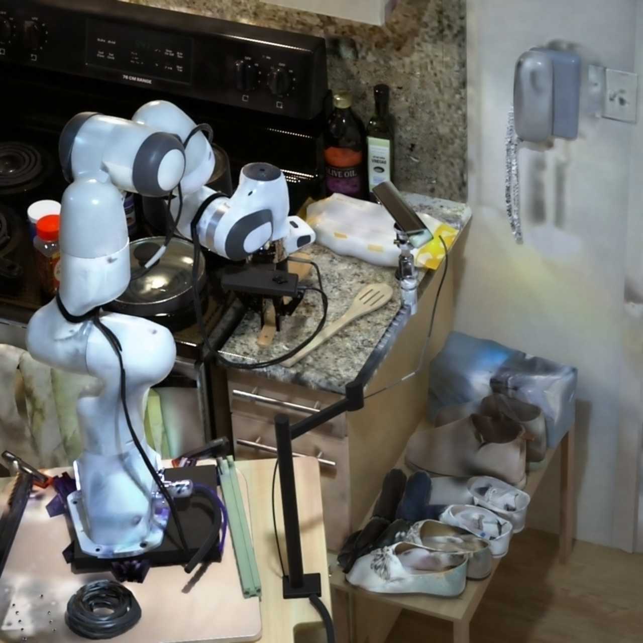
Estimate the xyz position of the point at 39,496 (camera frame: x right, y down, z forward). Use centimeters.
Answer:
(-49.7, 30.7, 430.4)

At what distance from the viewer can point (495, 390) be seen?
4.825m

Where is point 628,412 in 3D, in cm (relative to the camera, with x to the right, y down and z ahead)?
(63.3, 18.7, 504.6)

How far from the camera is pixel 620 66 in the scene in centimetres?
456.0

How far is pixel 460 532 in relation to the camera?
15.215 feet

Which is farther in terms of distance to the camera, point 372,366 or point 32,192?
point 32,192

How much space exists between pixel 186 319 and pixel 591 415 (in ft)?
3.332

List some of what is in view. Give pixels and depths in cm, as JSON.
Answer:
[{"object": "stove knob", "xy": [282, 81], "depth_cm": 473.7}, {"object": "shoe", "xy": [478, 569], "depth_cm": 457.3}, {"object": "grey wall-mounted box", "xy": [537, 82], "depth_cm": 456.6}]

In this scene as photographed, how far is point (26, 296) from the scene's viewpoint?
181.32 inches

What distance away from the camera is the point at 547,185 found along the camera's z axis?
15.715 ft

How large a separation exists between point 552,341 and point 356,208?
542 mm

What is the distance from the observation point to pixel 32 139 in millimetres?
5029

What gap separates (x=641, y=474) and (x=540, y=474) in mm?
347

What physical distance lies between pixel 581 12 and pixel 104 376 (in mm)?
1190

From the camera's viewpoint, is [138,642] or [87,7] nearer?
[138,642]

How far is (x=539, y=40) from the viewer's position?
4596 millimetres

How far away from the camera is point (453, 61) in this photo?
468.2 cm

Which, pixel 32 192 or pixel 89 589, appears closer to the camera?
pixel 89 589
